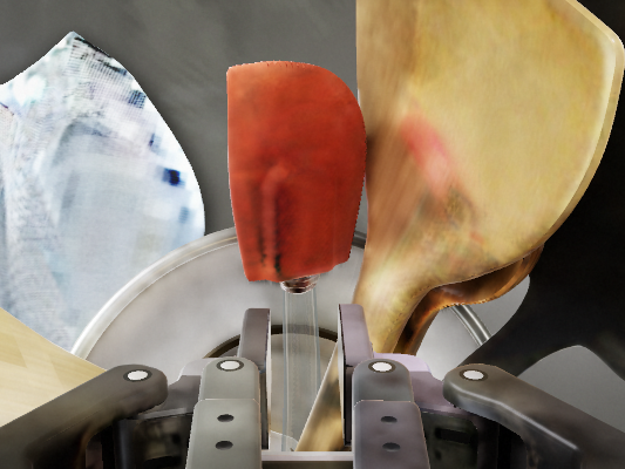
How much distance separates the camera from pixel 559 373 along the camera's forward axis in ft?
1.309

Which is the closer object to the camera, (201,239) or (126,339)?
(201,239)

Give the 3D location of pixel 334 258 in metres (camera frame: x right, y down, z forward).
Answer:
(0.007, 0.007, 0.245)

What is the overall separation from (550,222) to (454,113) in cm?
3.7

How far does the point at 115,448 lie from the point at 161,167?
27.0 centimetres

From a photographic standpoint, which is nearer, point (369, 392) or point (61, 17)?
point (369, 392)

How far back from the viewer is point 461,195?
20.2 centimetres

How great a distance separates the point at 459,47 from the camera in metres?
0.181

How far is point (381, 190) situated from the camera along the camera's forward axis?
0.750 ft

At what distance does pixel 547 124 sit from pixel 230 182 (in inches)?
3.53

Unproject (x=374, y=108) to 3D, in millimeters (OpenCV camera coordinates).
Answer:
(17, -34, 219)

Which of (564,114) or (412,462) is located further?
(564,114)

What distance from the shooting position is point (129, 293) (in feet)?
0.803

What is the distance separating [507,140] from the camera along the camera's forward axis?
0.587ft

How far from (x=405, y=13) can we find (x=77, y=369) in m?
0.128

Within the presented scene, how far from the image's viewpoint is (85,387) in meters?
0.157

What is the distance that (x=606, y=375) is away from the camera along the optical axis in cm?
39.9
